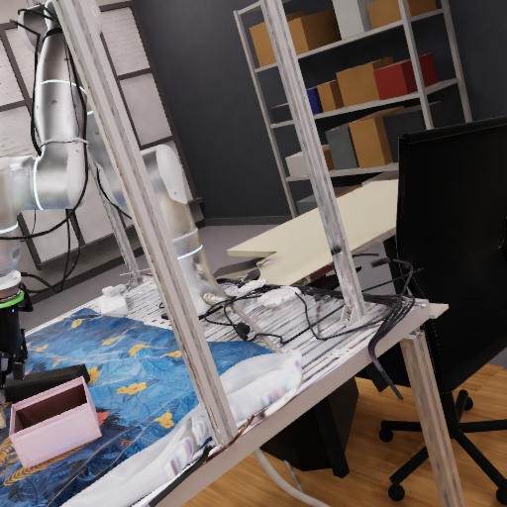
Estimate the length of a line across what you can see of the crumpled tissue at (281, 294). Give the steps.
True size ≈ 9.8 cm
Edges: (260, 303), (297, 288)
Size in pixels = √((297 − 260)² + (303 − 288)²) = 40 px
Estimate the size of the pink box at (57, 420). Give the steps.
True size ≈ 16.2 cm
Edges: (11, 440), (95, 405)
Size in pixels = √((95 − 11)² + (440 − 405)²) = 91 px
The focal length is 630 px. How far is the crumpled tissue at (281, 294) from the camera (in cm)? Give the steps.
Depth = focal length × true size ÷ size in pixels = 630 × 9.8 ÷ 40 = 154.3 cm
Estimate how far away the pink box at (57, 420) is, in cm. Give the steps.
Depth = focal length × true size ÷ size in pixels = 630 × 16.2 ÷ 91 = 112.2 cm
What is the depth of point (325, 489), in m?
2.019
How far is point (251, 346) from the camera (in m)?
1.343
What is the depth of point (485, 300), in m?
1.704
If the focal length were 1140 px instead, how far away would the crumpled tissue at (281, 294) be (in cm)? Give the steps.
Depth = focal length × true size ÷ size in pixels = 1140 × 9.8 ÷ 40 = 279.3 cm
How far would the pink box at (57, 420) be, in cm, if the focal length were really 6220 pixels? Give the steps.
Depth = focal length × true size ÷ size in pixels = 6220 × 16.2 ÷ 91 = 1107.3 cm
